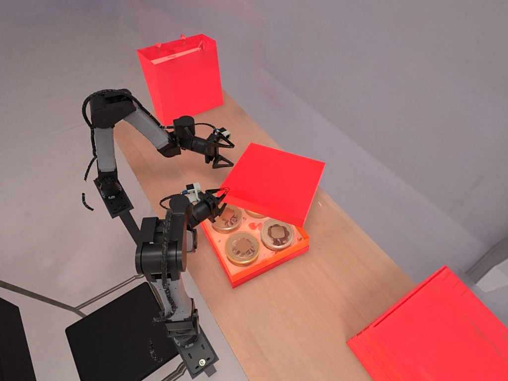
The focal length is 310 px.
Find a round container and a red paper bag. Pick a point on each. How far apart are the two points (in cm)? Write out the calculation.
Round container: at (243, 248), depth ≈ 97.1 cm
Red paper bag: at (195, 71), depth ≈ 131.0 cm
Gap across the image ≈ 72.4 cm
Depth gap = 131.0 - 97.1 = 33.9 cm
Straight-line distance = √(gap across the image² + depth gap²) = √(72.4² + 33.9²) = 79.9 cm
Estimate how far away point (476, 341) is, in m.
0.71
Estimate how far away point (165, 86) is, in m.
1.27
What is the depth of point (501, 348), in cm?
70.1
